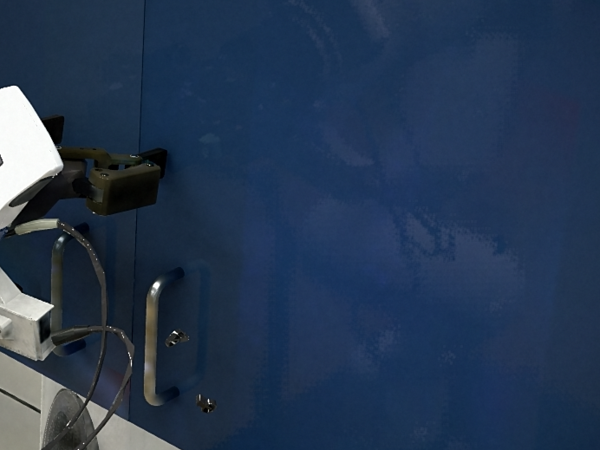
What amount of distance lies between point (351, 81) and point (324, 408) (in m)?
0.25

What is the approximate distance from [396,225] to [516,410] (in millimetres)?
145

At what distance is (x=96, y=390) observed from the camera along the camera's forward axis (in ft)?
5.53

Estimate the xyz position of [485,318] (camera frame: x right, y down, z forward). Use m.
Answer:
(0.121, 0.061, 1.398)

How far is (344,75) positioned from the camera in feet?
4.63

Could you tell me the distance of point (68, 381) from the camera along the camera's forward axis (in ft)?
5.59

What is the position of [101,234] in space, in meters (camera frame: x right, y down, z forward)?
(-0.150, 0.007, 1.622)

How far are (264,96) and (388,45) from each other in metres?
0.12

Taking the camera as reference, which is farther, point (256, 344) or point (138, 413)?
point (138, 413)

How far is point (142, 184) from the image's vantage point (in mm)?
1480

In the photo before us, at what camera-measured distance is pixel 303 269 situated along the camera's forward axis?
1.49 meters

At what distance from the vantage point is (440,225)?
4.587 ft

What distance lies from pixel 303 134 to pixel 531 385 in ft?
0.76

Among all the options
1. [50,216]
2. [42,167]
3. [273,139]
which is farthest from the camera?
[50,216]

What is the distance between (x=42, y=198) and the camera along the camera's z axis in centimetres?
144.4

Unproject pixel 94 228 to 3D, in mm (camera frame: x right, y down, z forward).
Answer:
(-156, 3, 1626)

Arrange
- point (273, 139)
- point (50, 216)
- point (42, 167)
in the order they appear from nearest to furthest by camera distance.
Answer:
1. point (42, 167)
2. point (273, 139)
3. point (50, 216)

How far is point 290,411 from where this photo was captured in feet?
5.08

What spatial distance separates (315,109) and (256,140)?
6.4 cm

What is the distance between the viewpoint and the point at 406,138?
139.4 cm

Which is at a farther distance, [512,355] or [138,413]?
[138,413]

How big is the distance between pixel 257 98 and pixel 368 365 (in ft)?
0.65
